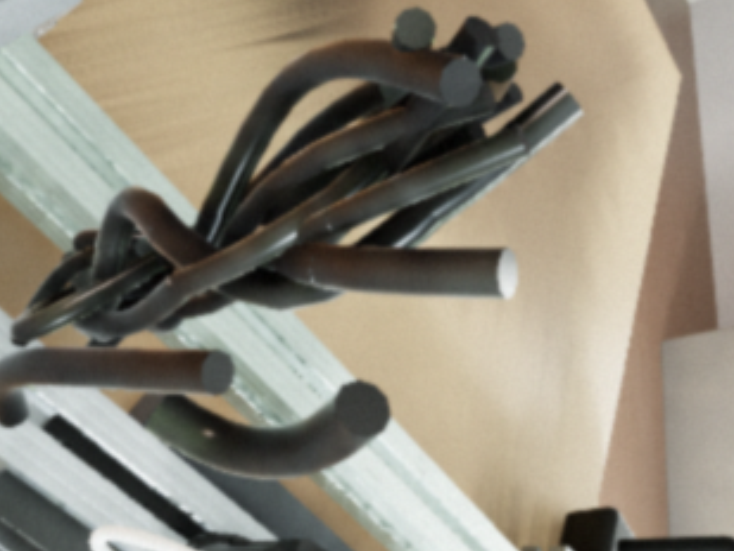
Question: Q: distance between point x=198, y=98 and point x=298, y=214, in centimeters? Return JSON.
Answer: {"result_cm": 28.5}

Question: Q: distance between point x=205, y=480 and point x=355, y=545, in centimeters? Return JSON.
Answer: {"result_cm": 13.2}

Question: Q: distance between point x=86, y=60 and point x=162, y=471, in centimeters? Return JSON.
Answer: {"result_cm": 19.9}

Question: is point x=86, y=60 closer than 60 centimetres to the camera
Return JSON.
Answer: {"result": true}

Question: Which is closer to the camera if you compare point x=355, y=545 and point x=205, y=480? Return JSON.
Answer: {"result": "point x=205, y=480"}

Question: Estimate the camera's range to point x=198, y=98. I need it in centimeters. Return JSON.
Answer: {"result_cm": 40.7}

